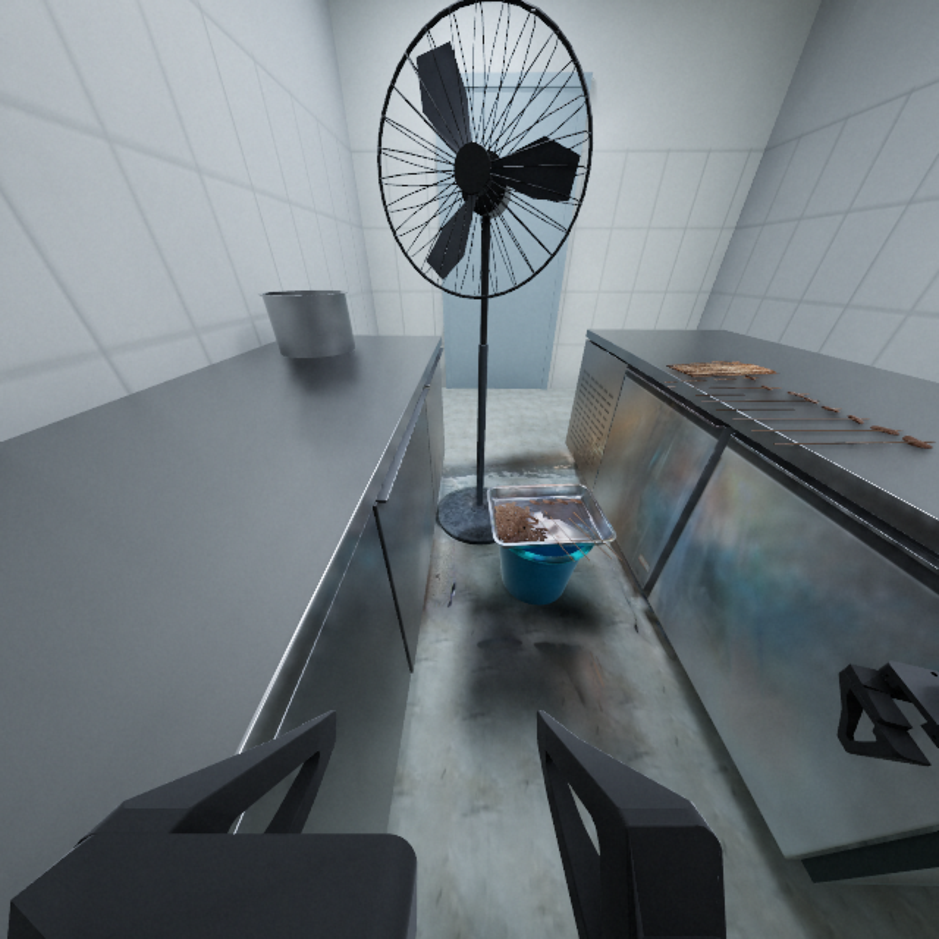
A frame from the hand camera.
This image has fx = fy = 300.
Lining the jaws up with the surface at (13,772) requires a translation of twenty-eight centimetres left and eight centimetres down.
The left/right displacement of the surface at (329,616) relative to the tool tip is fourteen centimetres left.
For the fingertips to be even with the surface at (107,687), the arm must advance eleven centimetres.
